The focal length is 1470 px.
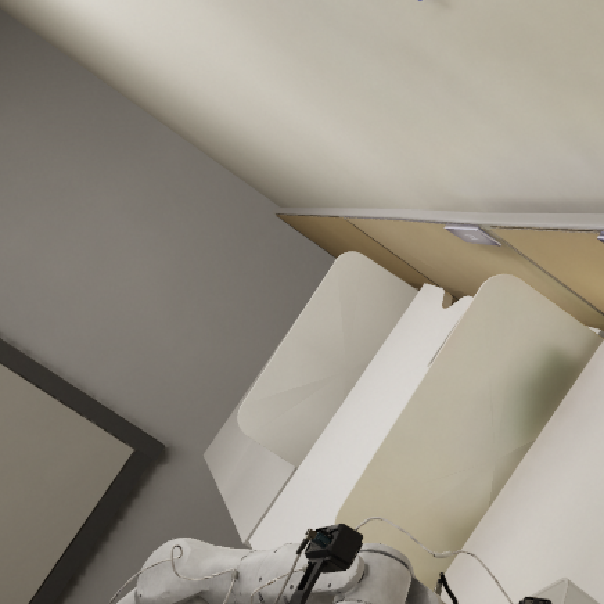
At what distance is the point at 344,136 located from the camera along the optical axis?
2791 mm

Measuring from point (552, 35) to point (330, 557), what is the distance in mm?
535

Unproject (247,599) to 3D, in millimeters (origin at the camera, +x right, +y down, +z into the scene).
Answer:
(-64, 349, 1716)

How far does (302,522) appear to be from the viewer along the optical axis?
133.57 inches

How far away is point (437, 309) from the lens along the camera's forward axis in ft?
11.491

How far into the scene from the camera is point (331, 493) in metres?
3.321

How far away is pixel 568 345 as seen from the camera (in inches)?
94.61

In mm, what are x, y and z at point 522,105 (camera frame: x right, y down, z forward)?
(257, -228, 1707)

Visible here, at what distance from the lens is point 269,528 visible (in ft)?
11.975

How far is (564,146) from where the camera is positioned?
1.753 meters

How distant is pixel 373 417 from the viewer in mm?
3410

